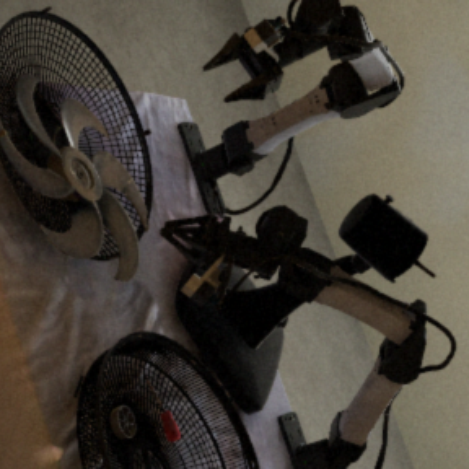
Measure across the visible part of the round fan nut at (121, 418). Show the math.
True size ≈ 5.0 cm
Edges: (119, 407), (125, 437)
Size in the image = sqrt((125 - 119)^2 + (437 - 407)^2) = 31 px
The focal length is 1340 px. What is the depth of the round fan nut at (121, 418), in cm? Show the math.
Distance from the camera = focal length * true size / size in the image = 1340 * 5.0 / 31 = 216.1 cm
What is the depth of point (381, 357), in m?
2.417
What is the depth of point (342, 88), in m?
2.472
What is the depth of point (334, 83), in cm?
248.9
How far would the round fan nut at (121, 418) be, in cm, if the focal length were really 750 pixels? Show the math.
Distance from the camera = focal length * true size / size in the image = 750 * 5.0 / 31 = 121.0 cm
